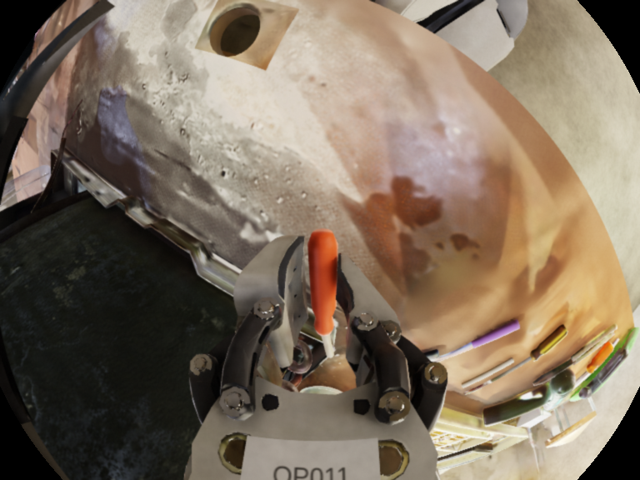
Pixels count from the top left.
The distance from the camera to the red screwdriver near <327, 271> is 0.119 m.
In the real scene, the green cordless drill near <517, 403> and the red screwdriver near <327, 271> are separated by 0.487 m, point to point.
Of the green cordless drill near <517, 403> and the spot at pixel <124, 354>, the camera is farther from the green cordless drill near <517, 403>.
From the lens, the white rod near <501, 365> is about 0.246 m away.
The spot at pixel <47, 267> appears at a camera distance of 0.117 m.
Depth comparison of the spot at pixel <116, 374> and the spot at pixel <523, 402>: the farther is the spot at pixel <523, 402>.
